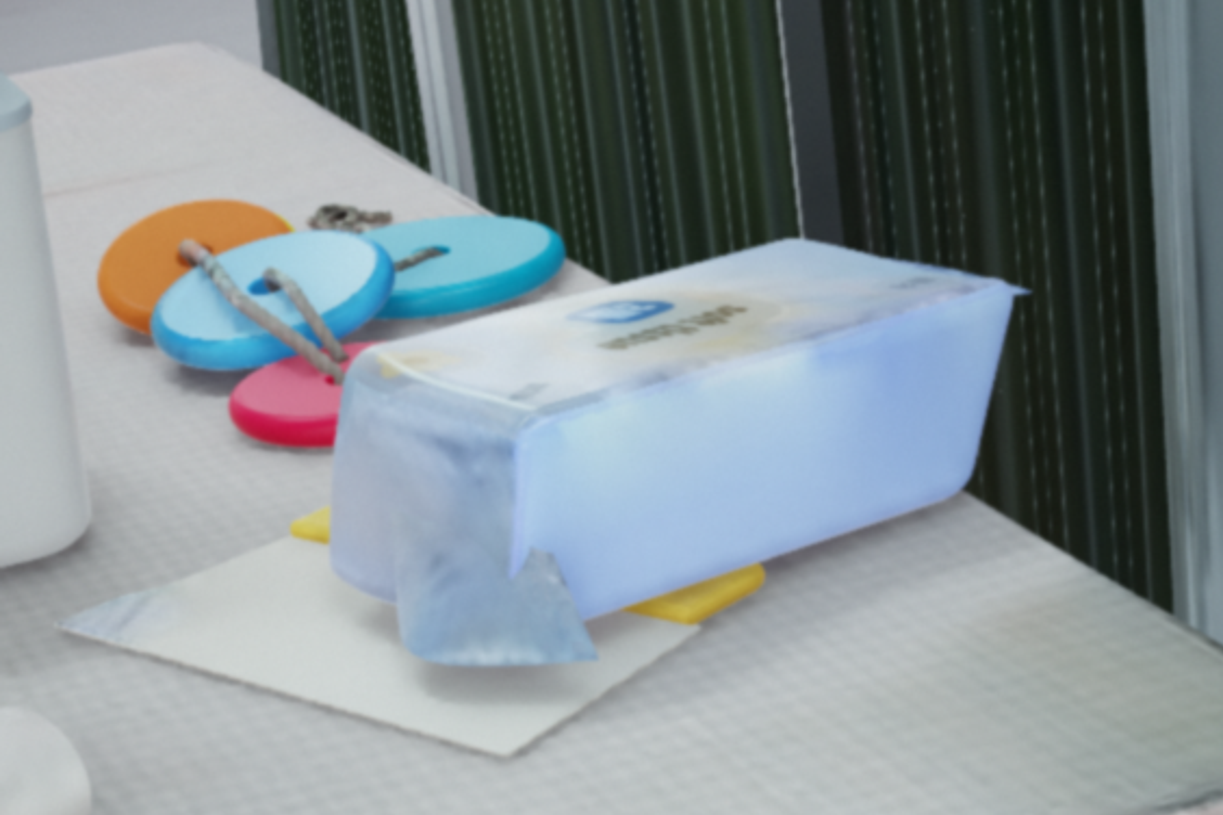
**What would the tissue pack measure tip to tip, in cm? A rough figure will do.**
It's 24 centimetres long.

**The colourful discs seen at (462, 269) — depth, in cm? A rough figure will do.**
It's roughly 141 centimetres from the lens.

